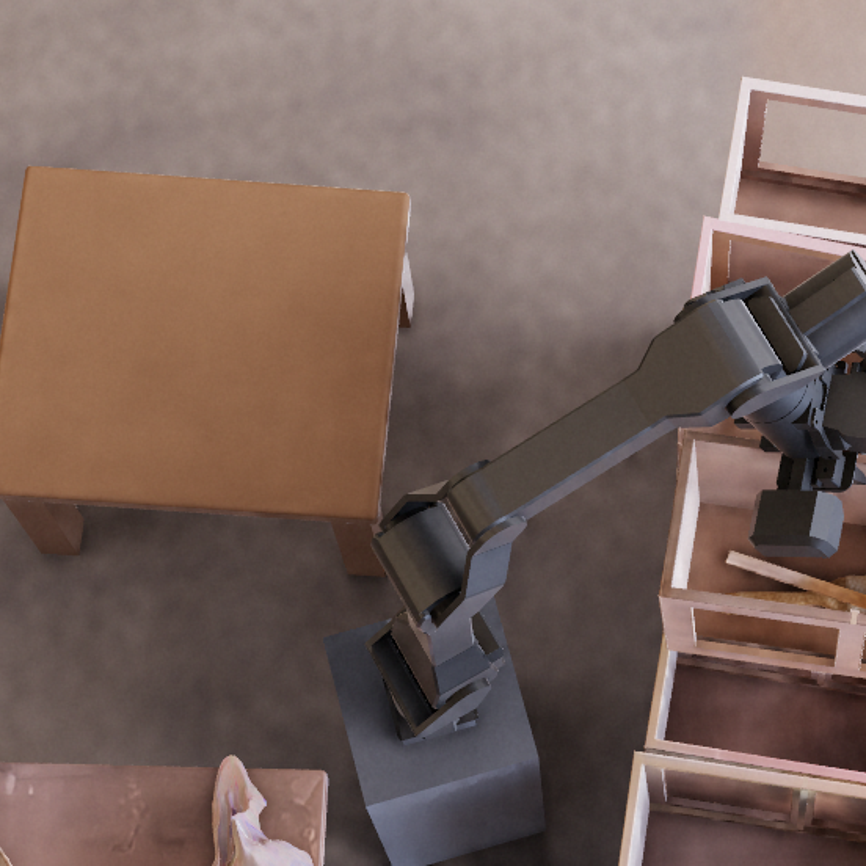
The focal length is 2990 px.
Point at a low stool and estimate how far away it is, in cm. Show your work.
Location: (200, 388)
Edge pixels: (187, 511), (211, 178)
Size in the image = √((211 - 187)² + (511 - 178)²) = 334 px
Actual size ≈ 30.1 cm
Depth = focal length × actual size / size in the image = 2990 × 30.1 / 334 = 269.5 cm
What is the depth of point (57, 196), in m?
2.629
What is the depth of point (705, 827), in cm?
251.6
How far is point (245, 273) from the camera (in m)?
2.612
